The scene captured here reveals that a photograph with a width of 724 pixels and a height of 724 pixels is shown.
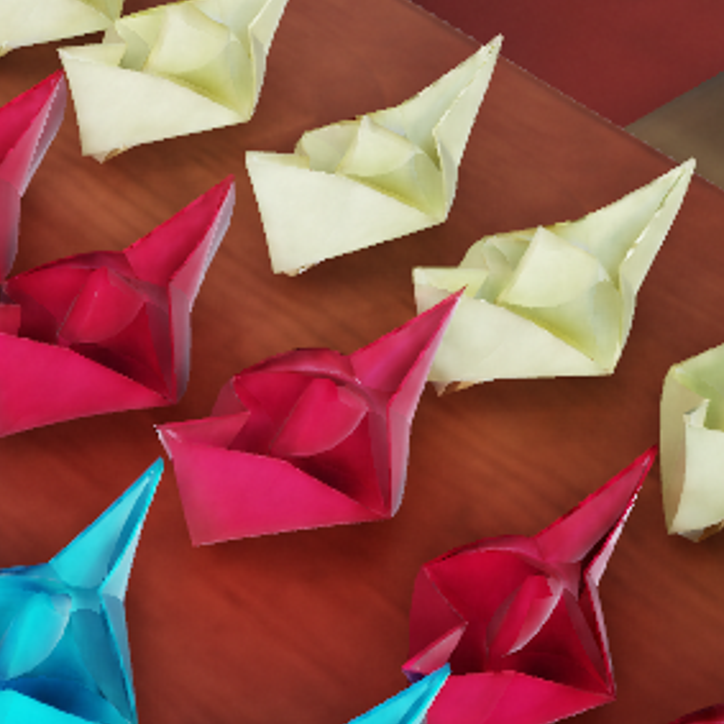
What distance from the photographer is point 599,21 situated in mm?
2041

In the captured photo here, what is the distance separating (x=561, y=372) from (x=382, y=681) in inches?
3.42

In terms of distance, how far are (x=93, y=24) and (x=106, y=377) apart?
0.138 meters

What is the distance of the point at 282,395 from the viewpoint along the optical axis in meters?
0.513

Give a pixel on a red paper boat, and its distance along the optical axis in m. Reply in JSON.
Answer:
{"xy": [497, 620], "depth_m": 0.464}

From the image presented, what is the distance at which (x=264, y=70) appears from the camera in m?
0.606

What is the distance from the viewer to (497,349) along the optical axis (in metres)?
0.528

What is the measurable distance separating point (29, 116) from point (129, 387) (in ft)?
0.276

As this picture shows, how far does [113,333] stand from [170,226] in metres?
0.026

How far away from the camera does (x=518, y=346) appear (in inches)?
20.78

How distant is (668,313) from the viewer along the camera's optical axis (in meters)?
0.567

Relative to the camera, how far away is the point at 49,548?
50.0 cm

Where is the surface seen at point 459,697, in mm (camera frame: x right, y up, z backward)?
(17, -58, -443)

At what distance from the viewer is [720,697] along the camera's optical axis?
18.90 inches

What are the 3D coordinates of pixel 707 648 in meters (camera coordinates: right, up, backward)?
(0.067, -0.055, -0.490)
